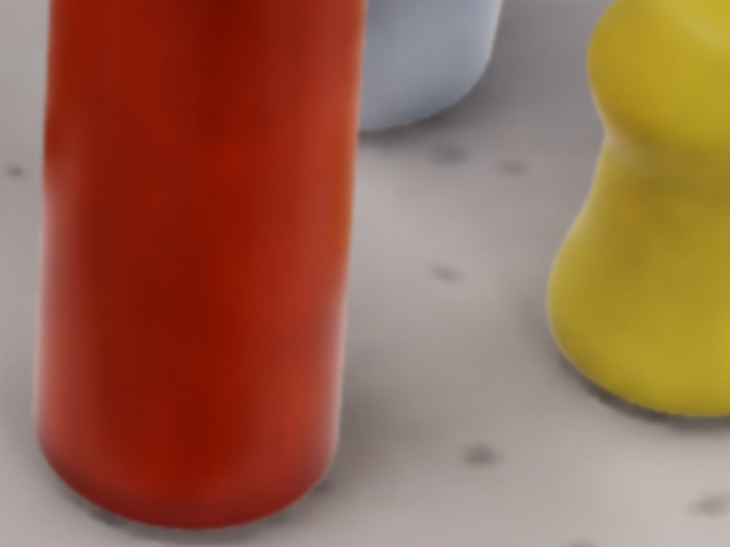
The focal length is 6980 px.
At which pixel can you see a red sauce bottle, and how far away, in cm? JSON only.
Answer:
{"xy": [170, 420], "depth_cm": 76.4}

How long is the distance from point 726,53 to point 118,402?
7.7 centimetres

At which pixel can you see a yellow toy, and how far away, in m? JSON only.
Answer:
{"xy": [718, 274], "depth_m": 0.784}

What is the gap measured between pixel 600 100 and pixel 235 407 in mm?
55

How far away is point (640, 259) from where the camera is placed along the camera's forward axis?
2.580 ft

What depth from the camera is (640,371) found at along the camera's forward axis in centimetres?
79.1

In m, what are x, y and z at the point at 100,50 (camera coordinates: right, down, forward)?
(-0.028, -0.024, 0.741)

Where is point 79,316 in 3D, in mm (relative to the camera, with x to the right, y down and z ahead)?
(-31, 5, 762)

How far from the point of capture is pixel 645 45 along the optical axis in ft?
2.54

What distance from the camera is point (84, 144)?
749 millimetres

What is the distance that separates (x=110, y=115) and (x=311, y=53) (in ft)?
0.07

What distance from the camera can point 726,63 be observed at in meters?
0.77

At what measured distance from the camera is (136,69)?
0.74 meters

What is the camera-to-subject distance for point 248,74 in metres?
0.74

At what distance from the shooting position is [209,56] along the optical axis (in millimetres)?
736
